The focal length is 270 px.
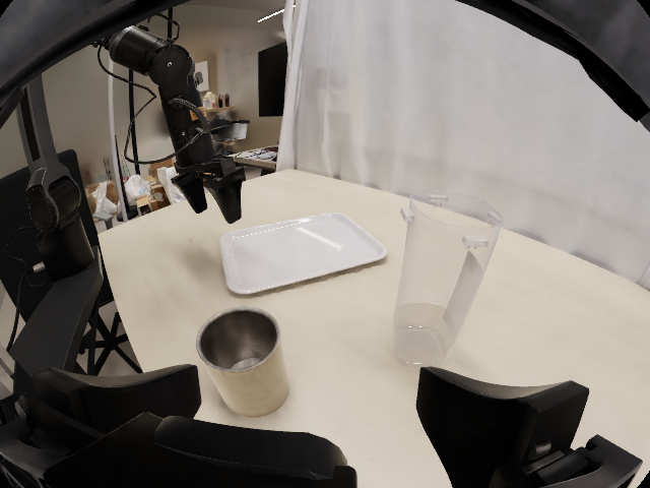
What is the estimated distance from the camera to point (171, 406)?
8.0 cm

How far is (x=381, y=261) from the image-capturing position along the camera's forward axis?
43.7 cm

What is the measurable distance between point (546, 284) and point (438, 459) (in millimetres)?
369

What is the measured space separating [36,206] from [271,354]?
0.414 meters

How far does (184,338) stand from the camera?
0.943 ft

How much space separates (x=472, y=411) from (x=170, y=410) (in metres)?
0.104

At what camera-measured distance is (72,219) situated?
30.1cm

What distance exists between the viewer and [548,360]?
0.769ft

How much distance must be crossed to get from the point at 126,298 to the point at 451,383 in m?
0.440

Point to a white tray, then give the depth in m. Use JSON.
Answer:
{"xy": [290, 256], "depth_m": 0.446}

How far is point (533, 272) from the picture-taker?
1.293ft

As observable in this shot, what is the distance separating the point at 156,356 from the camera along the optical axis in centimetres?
25.8

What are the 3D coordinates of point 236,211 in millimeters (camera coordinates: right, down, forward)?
(-123, -44, 362)

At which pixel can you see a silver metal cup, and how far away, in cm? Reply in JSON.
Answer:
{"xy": [249, 387], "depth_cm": 18.3}

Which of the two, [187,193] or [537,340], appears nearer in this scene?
[537,340]

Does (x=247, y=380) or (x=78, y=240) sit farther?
(x=78, y=240)

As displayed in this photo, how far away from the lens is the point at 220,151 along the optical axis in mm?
366

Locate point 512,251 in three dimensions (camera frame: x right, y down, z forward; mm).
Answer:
(377, 15, 460)

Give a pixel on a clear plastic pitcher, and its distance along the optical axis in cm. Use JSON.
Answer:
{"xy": [442, 238], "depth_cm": 17.6}

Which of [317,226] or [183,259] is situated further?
[317,226]
